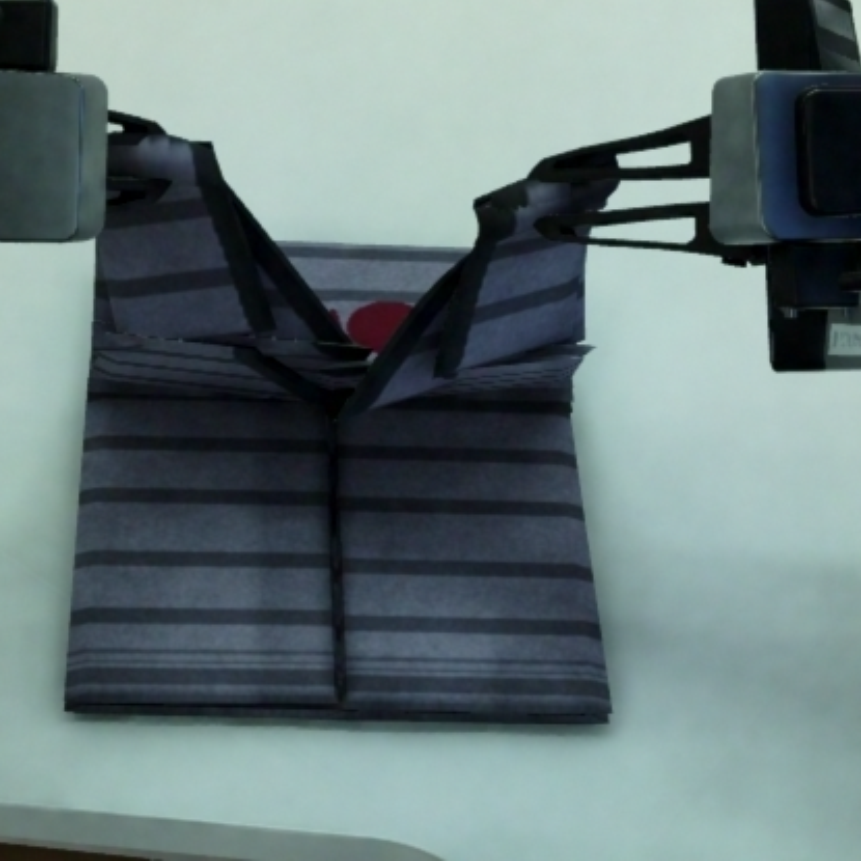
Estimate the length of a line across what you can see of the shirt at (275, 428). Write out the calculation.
Actual size ~ 16.6 cm
Edge pixels: (85, 423), (572, 436)
Size in the image = sqrt((572 - 85)**2 + (436 - 423)**2) = 487 px
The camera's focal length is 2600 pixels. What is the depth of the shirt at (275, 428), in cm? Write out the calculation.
Depth = focal length * actual size / size in the image = 2600 * 16.6 / 487 = 88.6 cm
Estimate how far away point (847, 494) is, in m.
0.896
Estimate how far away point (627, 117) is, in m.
1.063
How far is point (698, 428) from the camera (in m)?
0.917
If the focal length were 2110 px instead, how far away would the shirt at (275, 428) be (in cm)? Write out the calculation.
Depth = focal length * actual size / size in the image = 2110 * 16.6 / 487 = 71.9 cm
